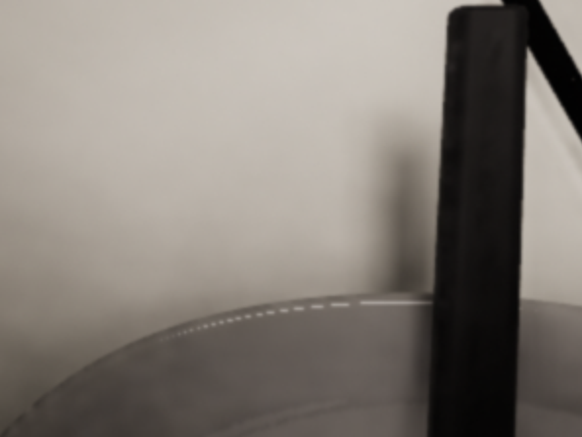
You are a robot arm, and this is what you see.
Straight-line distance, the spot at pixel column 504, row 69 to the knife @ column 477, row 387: 4.6 centimeters.
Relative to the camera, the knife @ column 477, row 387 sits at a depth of 14.5 centimeters.
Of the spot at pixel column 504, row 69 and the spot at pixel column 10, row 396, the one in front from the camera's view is the spot at pixel column 504, row 69.
